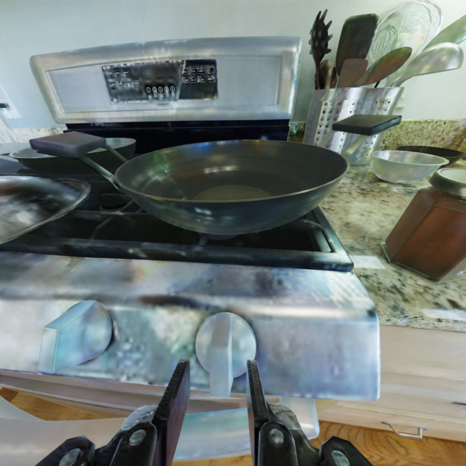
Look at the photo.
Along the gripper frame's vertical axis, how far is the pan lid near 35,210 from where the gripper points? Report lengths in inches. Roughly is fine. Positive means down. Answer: -5
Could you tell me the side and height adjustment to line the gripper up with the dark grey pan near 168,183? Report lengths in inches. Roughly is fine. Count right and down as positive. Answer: [-4, -7]
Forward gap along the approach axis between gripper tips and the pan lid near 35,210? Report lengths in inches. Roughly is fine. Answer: 4
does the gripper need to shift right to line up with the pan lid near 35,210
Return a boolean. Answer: false
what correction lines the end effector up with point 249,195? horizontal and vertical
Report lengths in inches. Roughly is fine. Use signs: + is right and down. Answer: [1, -6]
